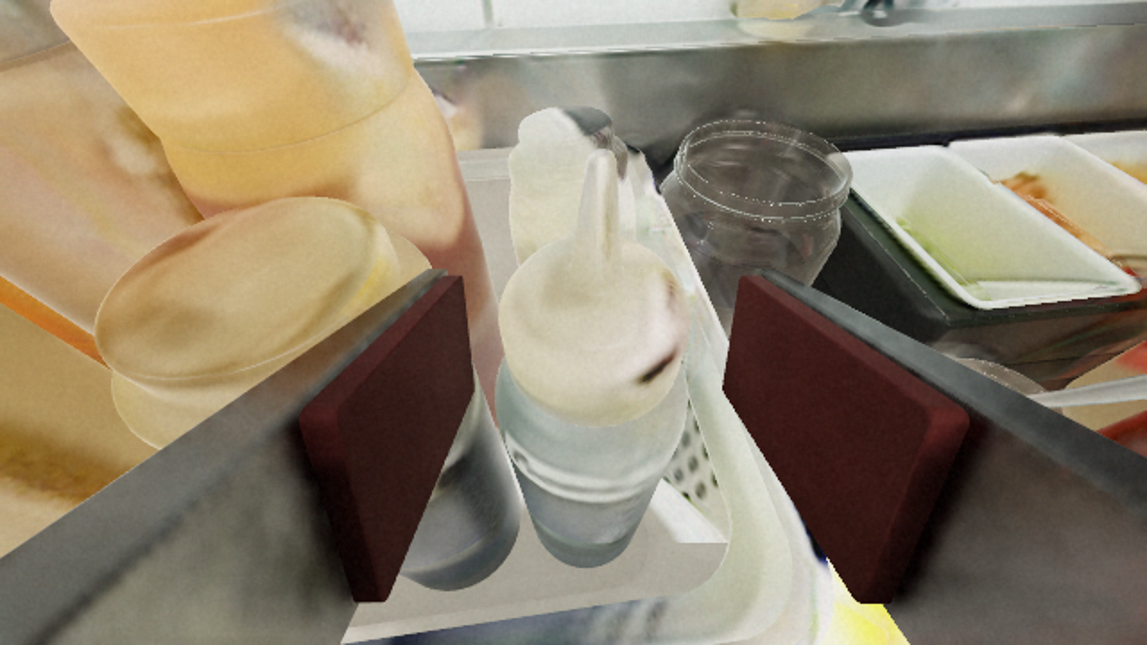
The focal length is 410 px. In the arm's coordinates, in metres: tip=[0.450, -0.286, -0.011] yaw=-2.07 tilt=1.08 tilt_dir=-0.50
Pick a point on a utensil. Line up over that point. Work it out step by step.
Utensil: at (1110, 389)
Spot straight below the gripper: (595, 393)
Offset right in the image ≈ 0.218 m
Offset up in the image ≈ 0.040 m
Image right, in the arm's axes = (cos(yaw), sin(yaw)) = (cos(-2.07), sin(-2.07)) = (-0.479, -0.878)
Image up, in the arm's axes = (-sin(yaw), cos(yaw)) = (0.878, -0.479)
Move = offset right · image right + offset up · image up = 0.218 · (-0.479, -0.878) + 0.040 · (0.878, -0.479) = (-0.069, -0.211) m
Goal = tip + move = (0.450, -0.286) + (-0.069, -0.211) = (0.381, -0.497) m
Distance to move = √((-0.069)² + (-0.211)²) = 0.222 m
Already lined up (within 0.02 m)? 0.222 ≥ 0.02, so no
